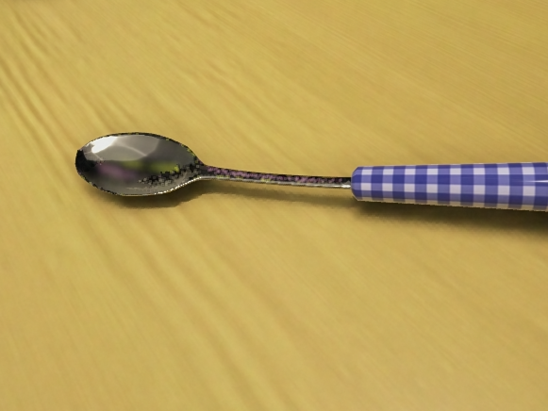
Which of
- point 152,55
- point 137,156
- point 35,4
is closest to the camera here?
point 137,156

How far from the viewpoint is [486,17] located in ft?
0.656

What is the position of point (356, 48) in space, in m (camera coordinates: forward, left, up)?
(0.198, -0.033, 0.063)

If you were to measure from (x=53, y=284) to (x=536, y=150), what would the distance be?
0.487 ft

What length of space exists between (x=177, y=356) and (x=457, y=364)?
0.067 metres

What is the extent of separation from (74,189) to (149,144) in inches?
1.10

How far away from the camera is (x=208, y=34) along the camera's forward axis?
21.9cm

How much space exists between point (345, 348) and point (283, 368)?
0.015 meters

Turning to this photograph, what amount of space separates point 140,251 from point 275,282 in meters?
0.042

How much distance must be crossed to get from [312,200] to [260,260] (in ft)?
0.082

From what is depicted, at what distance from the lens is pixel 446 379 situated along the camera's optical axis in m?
0.115

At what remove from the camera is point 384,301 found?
0.424ft

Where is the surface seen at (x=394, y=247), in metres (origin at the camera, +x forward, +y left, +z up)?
(0.139, -0.033, -0.011)

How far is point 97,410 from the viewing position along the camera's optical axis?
124 mm

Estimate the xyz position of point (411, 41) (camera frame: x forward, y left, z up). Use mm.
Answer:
(197, -56, 66)

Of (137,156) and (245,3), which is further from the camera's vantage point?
(245,3)

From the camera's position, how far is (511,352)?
0.382 ft

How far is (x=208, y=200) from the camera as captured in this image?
0.159m

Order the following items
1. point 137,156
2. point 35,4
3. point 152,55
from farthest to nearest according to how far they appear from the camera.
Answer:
point 35,4, point 152,55, point 137,156

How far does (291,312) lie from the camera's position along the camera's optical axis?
131mm

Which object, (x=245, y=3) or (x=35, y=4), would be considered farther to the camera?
(x=35, y=4)

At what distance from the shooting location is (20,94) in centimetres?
20.9
